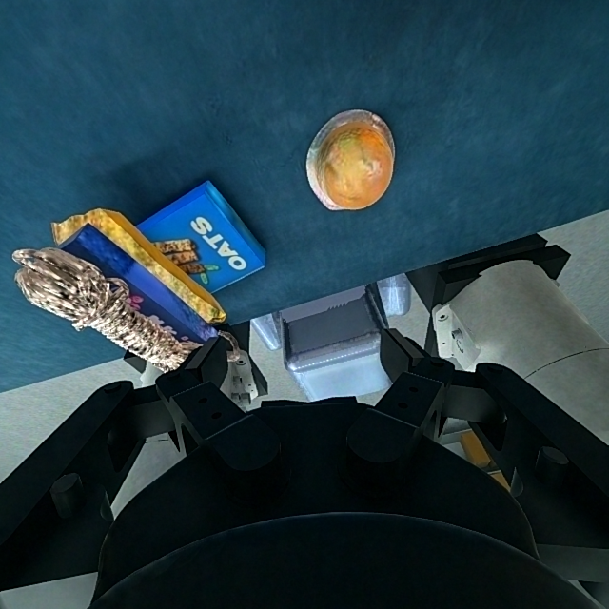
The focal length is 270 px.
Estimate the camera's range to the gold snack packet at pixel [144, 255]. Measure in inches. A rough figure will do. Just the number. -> 10
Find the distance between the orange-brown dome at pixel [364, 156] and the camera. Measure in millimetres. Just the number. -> 229
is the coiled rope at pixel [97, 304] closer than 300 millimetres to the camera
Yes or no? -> Yes
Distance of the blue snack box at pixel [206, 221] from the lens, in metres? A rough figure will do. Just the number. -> 0.26
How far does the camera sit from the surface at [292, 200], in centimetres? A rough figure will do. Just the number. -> 29
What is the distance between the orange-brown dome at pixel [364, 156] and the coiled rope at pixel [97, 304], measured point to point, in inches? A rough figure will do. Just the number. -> 10
